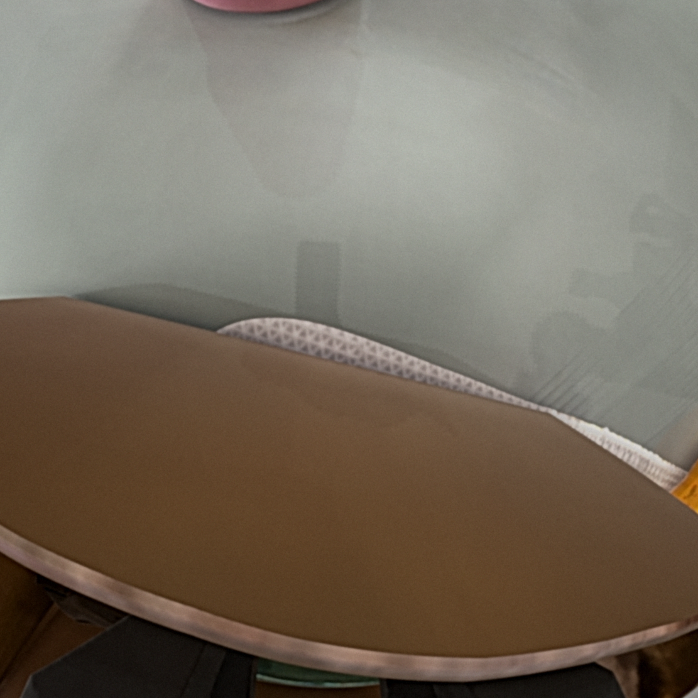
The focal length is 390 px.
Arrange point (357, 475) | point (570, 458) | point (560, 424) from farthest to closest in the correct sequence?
point (560, 424)
point (570, 458)
point (357, 475)

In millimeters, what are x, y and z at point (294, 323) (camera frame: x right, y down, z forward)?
(-15, -7, 106)

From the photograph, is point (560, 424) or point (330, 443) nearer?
point (330, 443)

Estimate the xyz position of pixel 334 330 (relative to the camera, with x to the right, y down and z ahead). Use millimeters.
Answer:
(-4, -5, 107)

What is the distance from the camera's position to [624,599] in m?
0.026

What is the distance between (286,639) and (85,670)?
0.117ft

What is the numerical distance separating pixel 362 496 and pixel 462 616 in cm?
1.7

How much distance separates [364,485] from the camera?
1.62 inches

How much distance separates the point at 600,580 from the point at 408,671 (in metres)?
0.025

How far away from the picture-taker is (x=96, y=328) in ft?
0.233

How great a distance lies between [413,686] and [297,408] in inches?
2.76

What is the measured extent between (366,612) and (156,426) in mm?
30

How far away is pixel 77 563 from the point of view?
0.018 m

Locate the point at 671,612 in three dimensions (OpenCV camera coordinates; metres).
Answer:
(0.033, 0.026, 0.024)

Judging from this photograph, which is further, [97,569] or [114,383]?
[114,383]

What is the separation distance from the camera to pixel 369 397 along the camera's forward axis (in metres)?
0.079

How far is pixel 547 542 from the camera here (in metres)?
0.036

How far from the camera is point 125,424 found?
0.124ft

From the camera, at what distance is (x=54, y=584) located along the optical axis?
0.089 metres

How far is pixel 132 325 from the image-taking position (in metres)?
0.083

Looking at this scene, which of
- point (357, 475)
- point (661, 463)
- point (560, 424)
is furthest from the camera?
point (661, 463)

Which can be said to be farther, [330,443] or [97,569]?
[330,443]
